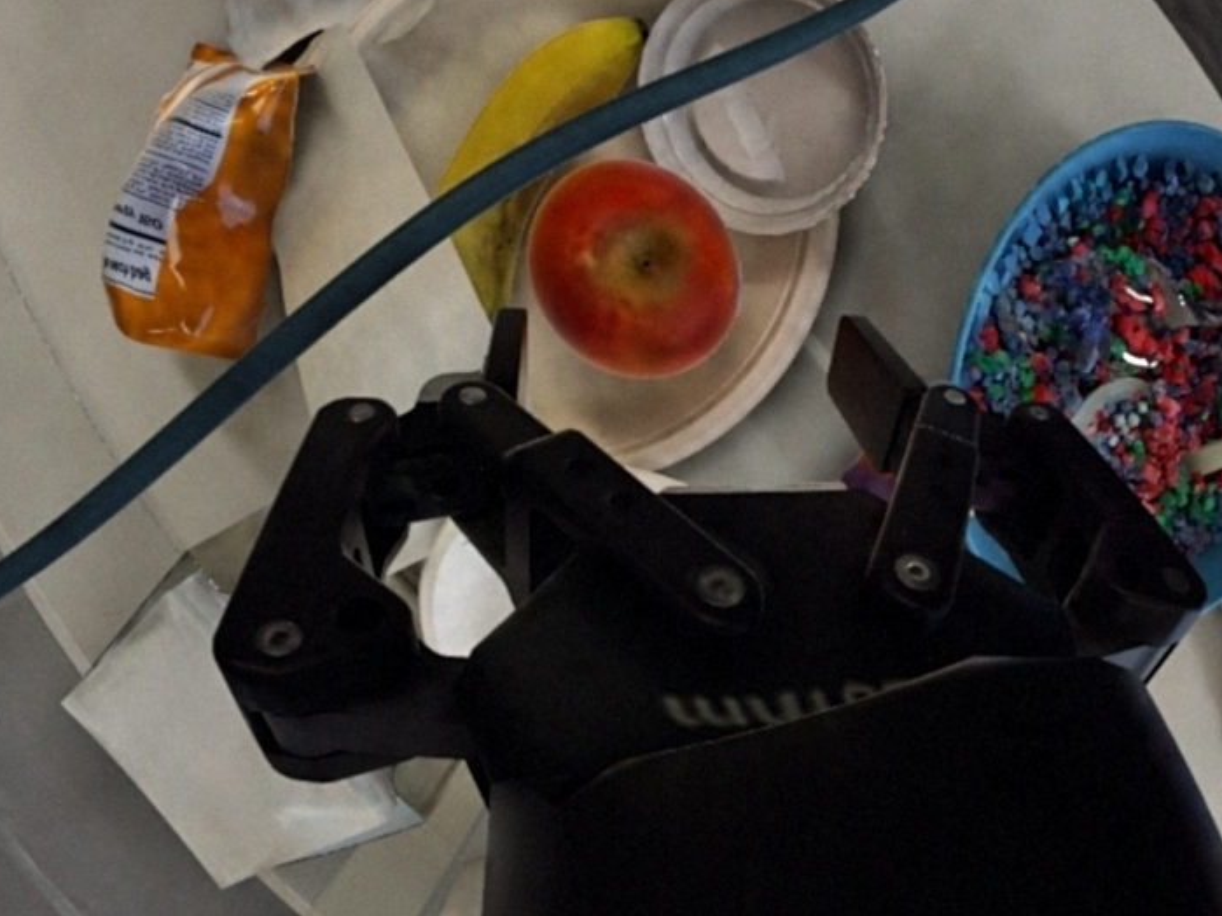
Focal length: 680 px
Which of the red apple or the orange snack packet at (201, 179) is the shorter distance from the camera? The red apple is closest.
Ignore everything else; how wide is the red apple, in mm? About 64 mm across.
